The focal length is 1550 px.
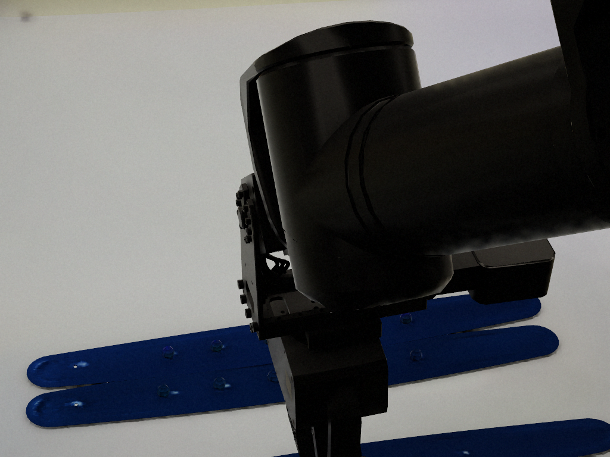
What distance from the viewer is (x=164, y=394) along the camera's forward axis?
110.7 cm

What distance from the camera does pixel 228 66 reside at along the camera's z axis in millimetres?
1455

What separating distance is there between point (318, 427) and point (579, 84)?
392 mm

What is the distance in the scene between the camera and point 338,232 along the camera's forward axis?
69.9 cm

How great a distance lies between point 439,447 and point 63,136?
0.471 meters

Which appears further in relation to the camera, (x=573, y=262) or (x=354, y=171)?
(x=573, y=262)

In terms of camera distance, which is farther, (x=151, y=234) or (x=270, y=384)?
(x=151, y=234)

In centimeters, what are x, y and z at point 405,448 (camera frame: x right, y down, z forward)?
(7.0, 15.4, 108.2)

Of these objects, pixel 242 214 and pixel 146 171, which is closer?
pixel 242 214

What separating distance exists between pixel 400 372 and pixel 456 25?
505mm

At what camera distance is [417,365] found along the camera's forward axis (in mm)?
1147

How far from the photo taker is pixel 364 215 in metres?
0.680

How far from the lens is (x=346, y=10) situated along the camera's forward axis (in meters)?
1.546

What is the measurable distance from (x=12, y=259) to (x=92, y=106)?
221 millimetres

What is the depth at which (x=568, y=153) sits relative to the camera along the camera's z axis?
570 millimetres

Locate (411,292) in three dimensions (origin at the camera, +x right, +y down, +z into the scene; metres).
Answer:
(0.049, 0.029, 0.705)

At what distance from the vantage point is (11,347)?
45.09 inches
